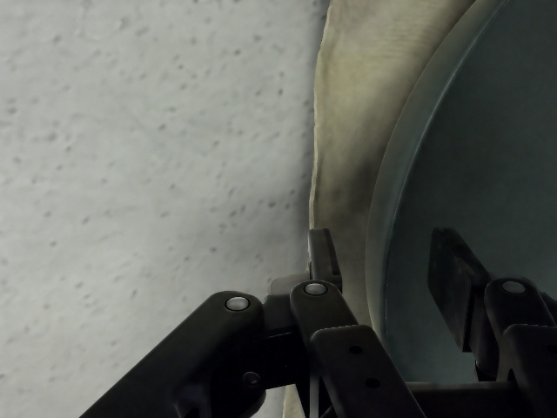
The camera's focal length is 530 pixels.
wrist-cam fingertip alignment to the spot at pixel column 507, row 87: right by 5cm, up by 5cm
claw tip to the spot at pixel column 316, row 220 distance: 3cm
approach-axis distance from the jaw tips to the spot at pixel column 474, row 148: 4cm
L/R of the spot at pixel column 474, row 148 w.r.t. gripper: right
the spot at pixel column 507, row 87 distance along gripper axis: 5cm
